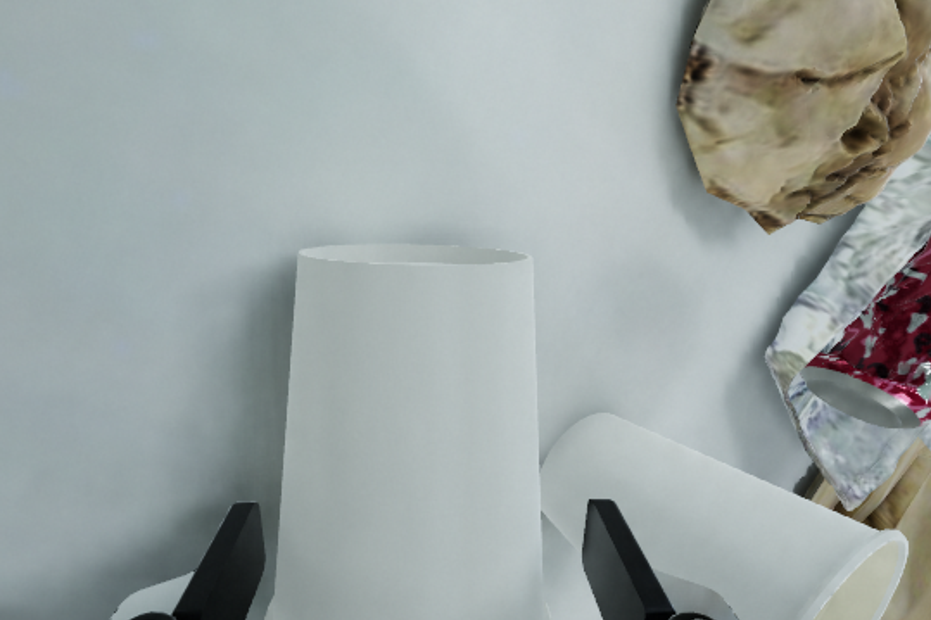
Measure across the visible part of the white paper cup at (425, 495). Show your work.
Actual span ≈ 6.0 cm
Endpoints: (281, 490), (540, 499)
Span in the image = √((540 − 281)² + (499 − 490)²) = 259 px
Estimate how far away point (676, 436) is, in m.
0.275
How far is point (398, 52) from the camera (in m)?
0.136
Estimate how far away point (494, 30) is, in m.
0.147
